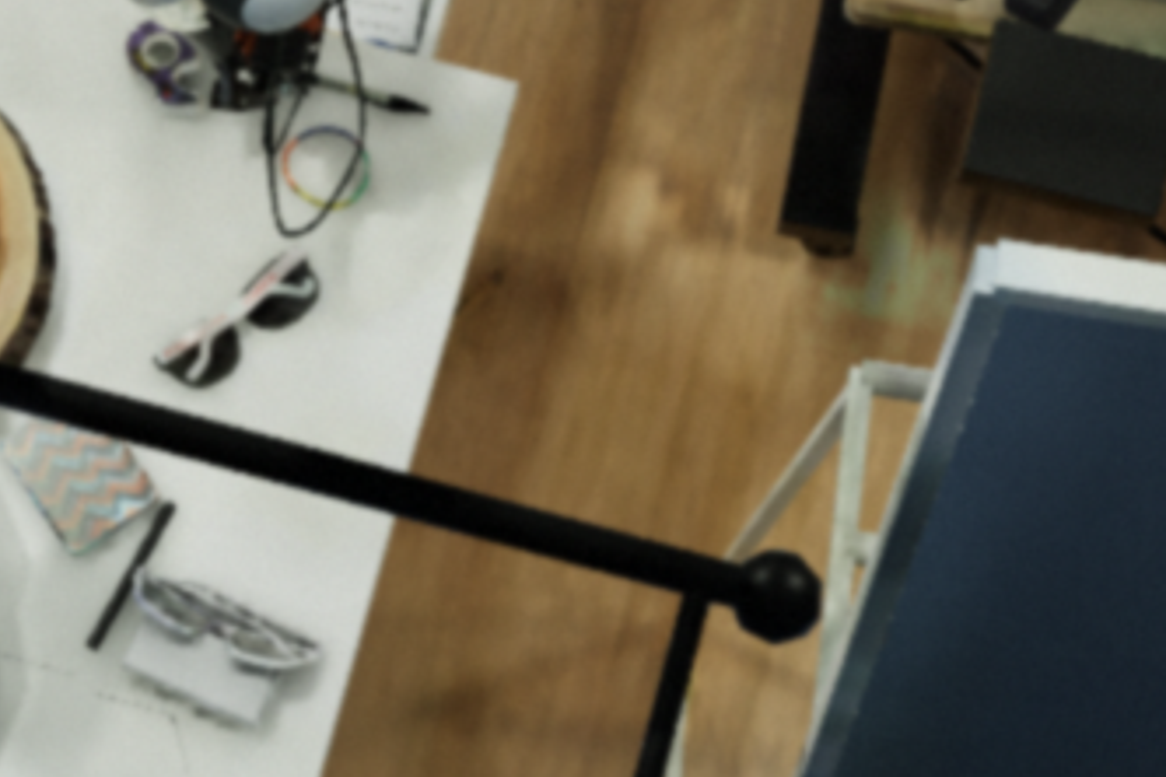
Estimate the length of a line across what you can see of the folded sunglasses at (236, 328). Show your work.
True span ≈ 13.3 cm
Edges: (175, 377), (311, 270)
Span in the image = √((311 − 175)² + (377 − 270)²) = 173 px
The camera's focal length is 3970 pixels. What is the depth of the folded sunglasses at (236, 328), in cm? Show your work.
Depth = focal length × true span ÷ span in the image = 3970 × 13.3 ÷ 173 = 305.2 cm
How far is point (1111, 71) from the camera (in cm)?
308.0
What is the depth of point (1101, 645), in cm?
247.7
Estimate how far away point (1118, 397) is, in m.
2.21
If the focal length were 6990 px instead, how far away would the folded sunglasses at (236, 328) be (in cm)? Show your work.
Depth = focal length × true span ÷ span in the image = 6990 × 13.3 ÷ 173 = 537.4 cm
